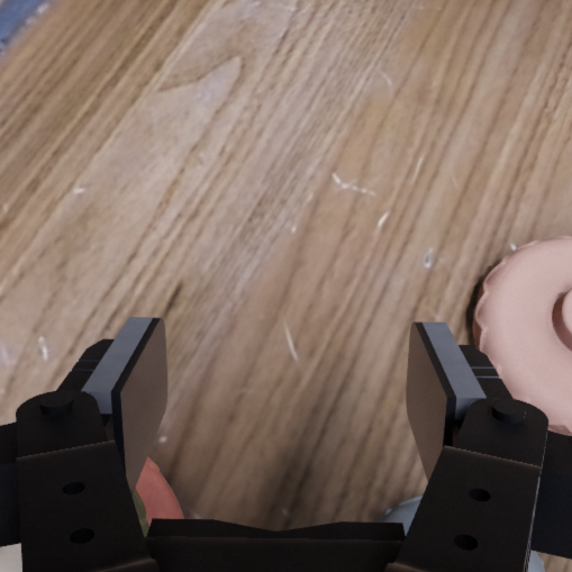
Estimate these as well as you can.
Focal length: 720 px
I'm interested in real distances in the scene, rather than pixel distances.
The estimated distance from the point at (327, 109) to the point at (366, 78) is 25 millimetres.
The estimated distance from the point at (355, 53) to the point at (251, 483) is 194 millimetres.
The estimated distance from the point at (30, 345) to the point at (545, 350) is 181 millimetres.
